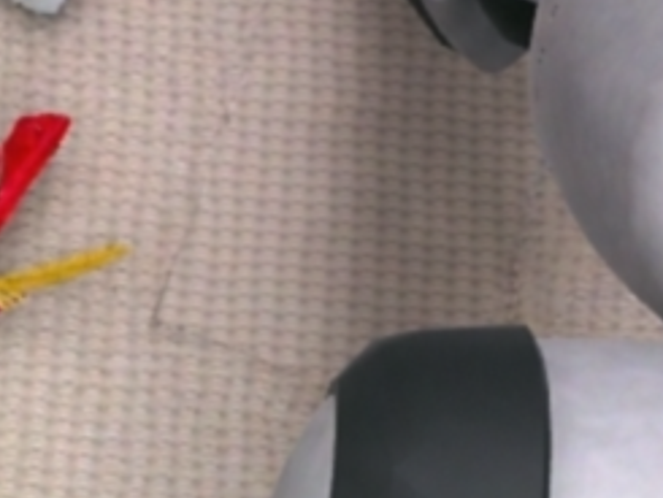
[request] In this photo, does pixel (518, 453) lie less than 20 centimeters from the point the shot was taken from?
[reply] No
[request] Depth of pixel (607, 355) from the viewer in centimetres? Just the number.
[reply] 39.6
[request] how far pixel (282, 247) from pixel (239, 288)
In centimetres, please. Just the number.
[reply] 2.9
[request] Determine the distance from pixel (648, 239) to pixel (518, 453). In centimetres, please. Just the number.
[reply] 7.5
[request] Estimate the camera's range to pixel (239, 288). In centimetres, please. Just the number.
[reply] 98.9
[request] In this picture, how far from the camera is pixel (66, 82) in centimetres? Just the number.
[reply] 99.1
